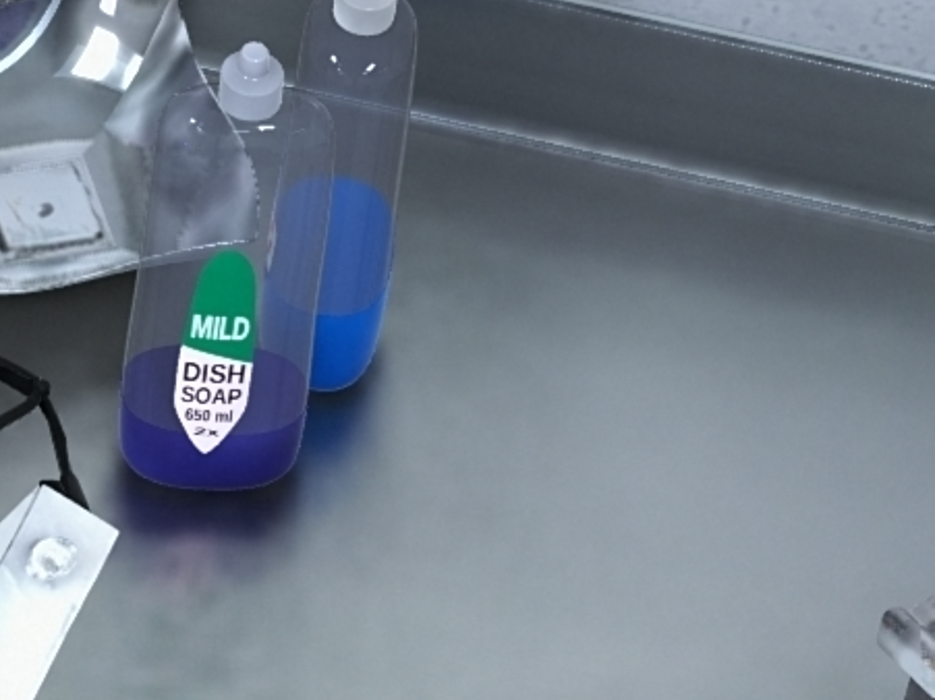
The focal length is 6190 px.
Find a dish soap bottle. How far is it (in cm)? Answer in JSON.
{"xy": [208, 406], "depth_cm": 287.0}
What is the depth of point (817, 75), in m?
3.00
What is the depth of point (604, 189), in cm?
306.3
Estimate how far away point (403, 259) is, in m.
3.02
